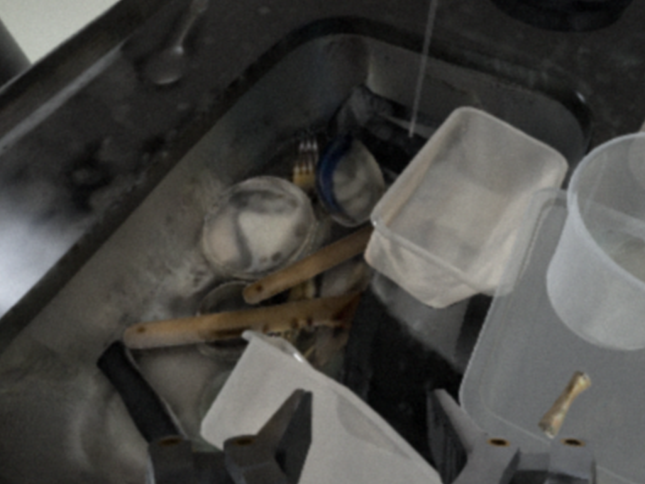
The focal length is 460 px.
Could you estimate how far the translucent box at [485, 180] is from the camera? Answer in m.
approx. 0.44 m
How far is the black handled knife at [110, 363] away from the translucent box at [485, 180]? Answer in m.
approx. 0.36 m
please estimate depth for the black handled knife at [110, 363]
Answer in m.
approx. 0.38 m
